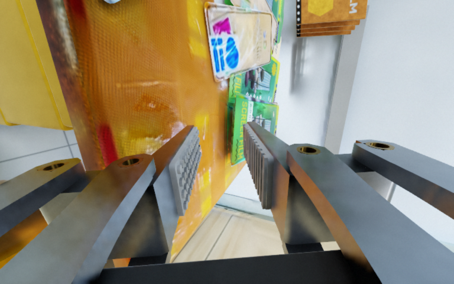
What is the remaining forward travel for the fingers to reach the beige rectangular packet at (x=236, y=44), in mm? Around 135 mm forward.
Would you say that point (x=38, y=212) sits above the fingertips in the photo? No.
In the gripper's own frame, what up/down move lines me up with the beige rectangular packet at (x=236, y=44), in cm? You'd move 8.7 cm up.
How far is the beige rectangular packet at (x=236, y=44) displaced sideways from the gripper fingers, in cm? 2.2 cm right or so.
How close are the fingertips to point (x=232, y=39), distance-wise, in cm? 15.5 cm in a straight line.
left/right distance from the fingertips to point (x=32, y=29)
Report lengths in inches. Probably 12.7 in left.
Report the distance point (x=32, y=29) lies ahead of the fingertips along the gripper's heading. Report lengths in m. It's 0.235 m.
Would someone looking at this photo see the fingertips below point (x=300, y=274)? No.
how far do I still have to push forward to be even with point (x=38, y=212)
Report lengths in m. 0.092 m or so.
